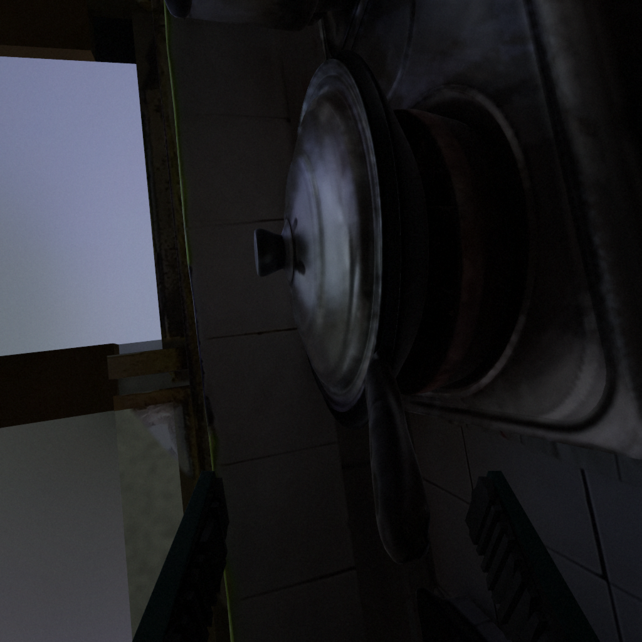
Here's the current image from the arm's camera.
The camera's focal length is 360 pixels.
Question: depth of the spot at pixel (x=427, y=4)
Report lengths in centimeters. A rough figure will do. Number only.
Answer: 27

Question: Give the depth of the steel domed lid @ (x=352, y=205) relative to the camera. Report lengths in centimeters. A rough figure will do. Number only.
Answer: 22

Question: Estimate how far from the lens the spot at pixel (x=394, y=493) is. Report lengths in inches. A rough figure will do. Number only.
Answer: 5

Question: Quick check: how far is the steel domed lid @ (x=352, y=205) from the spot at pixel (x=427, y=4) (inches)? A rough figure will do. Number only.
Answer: 7

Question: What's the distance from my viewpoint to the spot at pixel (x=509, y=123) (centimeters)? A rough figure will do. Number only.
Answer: 21

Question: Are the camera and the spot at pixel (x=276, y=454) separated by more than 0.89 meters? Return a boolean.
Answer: False

